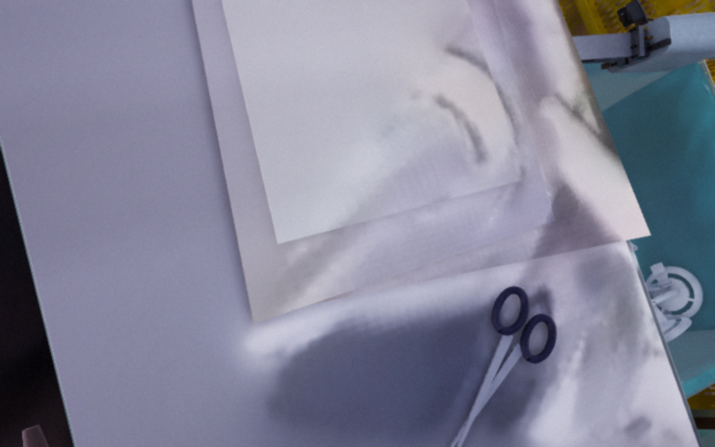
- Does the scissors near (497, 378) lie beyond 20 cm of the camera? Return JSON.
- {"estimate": true}
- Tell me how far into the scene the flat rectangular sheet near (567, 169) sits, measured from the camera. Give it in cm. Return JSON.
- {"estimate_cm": 50.7}
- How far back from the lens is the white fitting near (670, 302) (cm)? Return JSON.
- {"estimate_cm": 135.8}
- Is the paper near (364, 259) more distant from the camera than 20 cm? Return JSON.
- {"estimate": true}
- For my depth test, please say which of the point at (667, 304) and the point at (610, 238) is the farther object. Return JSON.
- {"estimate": "point at (667, 304)"}
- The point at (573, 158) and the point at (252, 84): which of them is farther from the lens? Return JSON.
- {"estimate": "point at (573, 158)"}
